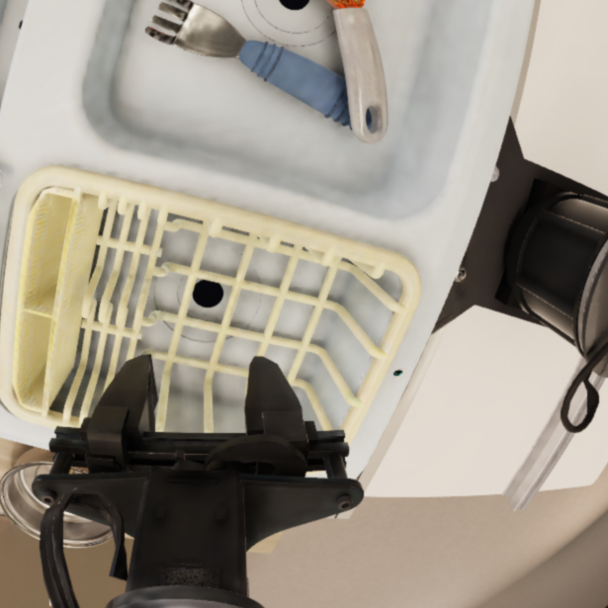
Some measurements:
- the yellow dish rack at (48, 323) depth value (m): 0.214
- the blue handled fork at (292, 67) range from camera (m): 0.210
- proximity winner the spot at (17, 54) vs the spot at (410, 96): spot at (17, 54)
